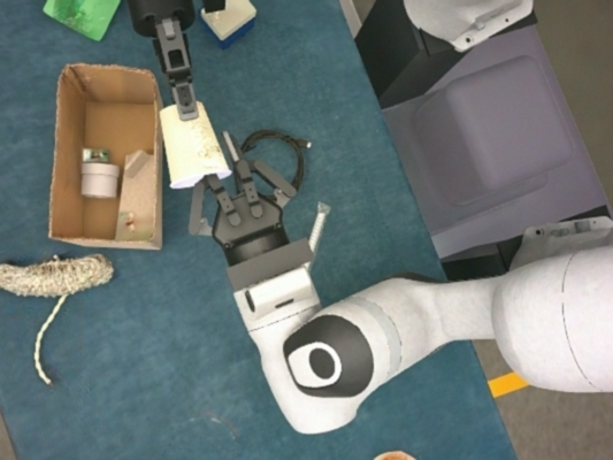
Q1. If you measured straight from the small round lidded jar at 90,181 to the cup at 186,161 with a ruler, what would you get?
A1. 31.3 cm

Q2. Okay, how far behind the cup at 186,161 does the wrapped tube at 315,238 sit?
A2. 33.3 cm

Q3. Is the small round lidded jar at 90,181 nearer than 50 cm to the camera or not? (yes/no)
A3. No

Q4. the depth at the surface at 507,280?
A4. 57.6 cm

Q5. Could you estimate how far the surface at 576,245 is from the camera?
A5. 102.0 cm

Q6. From this vantage point, how far off is the surface at 411,50?
A6. 121.5 cm

Q7. Which is closer to the camera if you compare the surface at 493,323 and the surface at 559,442?
A7. The surface at 493,323

